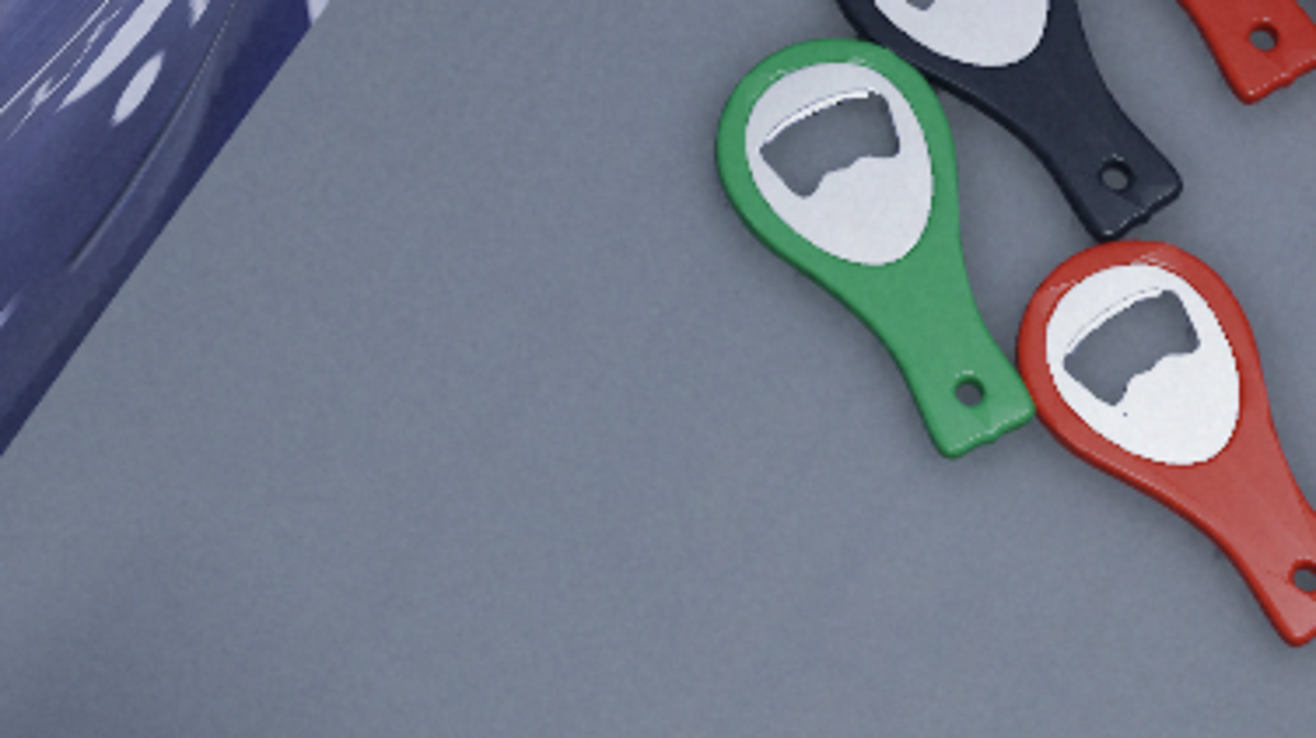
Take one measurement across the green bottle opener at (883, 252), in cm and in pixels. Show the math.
Actual size ≈ 9.5 cm
Endpoints: (782, 48), (981, 447)
Size in pixels = √((981 - 782)² + (447 - 48)²) = 446 px
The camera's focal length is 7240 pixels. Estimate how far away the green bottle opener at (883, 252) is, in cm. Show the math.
Depth = focal length · actual size / size in pixels = 7240 · 9.5 / 446 = 154.2 cm
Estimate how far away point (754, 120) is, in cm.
150.9
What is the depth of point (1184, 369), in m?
1.504
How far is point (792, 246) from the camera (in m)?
1.501
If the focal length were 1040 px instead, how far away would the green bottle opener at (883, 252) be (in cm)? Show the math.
Depth = focal length · actual size / size in pixels = 1040 · 9.5 / 446 = 22.2 cm
